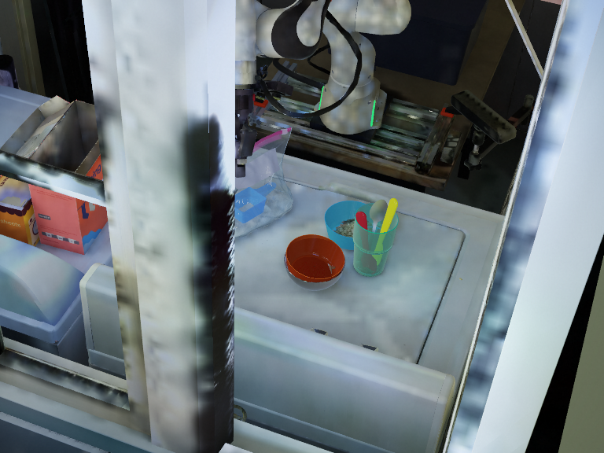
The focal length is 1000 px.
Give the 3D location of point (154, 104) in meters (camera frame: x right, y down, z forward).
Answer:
(-0.159, -0.131, 1.073)

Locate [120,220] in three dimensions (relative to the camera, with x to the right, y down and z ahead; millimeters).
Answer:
(-225, -7, 1236)

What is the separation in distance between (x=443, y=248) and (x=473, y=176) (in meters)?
1.65

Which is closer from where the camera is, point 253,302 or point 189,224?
point 189,224

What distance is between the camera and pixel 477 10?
2.77m

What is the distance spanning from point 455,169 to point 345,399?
2.17m

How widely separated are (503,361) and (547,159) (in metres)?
0.28

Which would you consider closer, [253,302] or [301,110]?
[253,302]

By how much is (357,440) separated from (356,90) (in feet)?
3.47

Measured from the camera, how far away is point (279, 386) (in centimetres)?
174.1

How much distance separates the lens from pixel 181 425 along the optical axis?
1.46m

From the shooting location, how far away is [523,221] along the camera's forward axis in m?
0.98

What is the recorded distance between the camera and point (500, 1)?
3218 millimetres

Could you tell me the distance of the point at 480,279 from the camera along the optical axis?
81.21 inches

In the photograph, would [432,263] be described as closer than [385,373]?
No

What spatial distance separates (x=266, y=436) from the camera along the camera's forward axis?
154.8cm

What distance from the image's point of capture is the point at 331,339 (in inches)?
66.58

